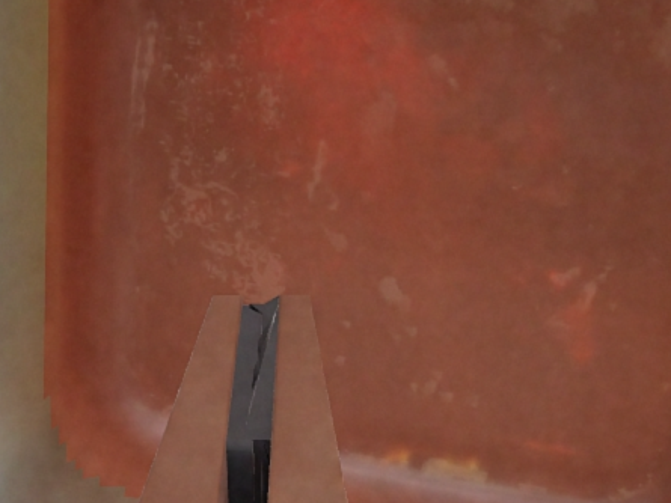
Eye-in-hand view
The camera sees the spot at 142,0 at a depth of 34.2 cm.
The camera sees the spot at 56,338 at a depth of 35.5 cm.
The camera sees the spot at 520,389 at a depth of 37.8 cm.
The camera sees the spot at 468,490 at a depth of 39.2 cm.
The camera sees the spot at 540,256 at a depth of 35.8 cm.
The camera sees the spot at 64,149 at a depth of 33.3 cm.
